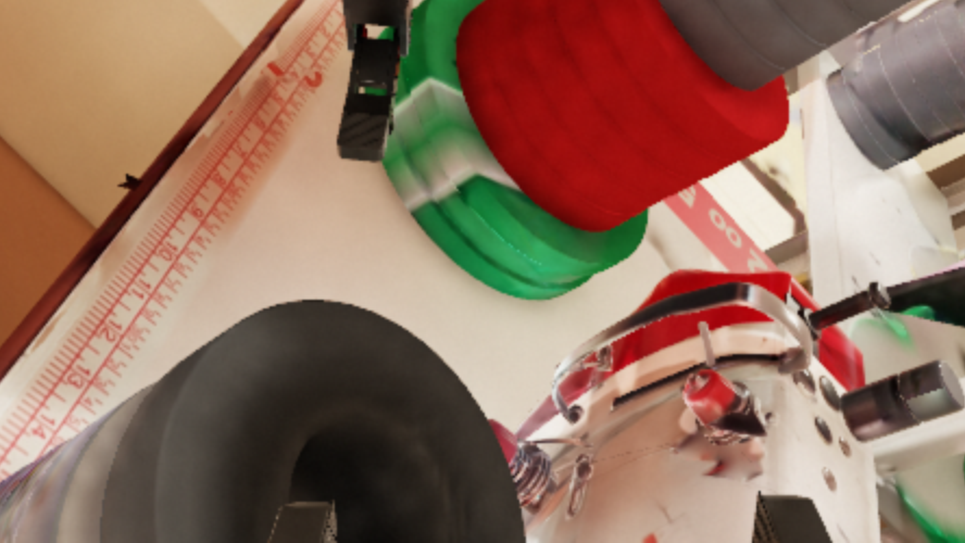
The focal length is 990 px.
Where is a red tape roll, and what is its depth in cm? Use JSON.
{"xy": [618, 124], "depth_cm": 53.6}
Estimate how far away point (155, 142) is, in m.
1.231
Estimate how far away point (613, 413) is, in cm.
36.8
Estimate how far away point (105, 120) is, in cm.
123.7
